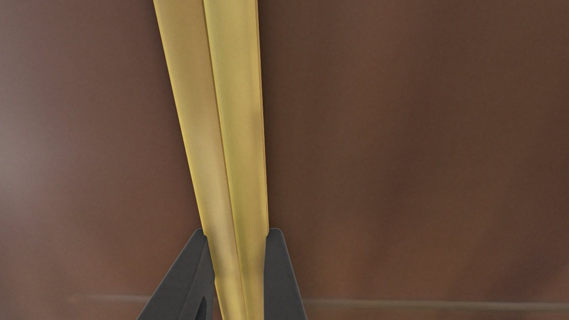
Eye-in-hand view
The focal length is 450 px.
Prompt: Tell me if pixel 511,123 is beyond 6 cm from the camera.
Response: yes

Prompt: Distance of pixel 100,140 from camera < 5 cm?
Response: no

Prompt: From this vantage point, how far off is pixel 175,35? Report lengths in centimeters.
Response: 6.7 cm

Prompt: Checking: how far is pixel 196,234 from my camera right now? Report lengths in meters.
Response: 0.103 m

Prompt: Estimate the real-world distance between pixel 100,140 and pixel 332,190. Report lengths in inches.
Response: 2.2 in

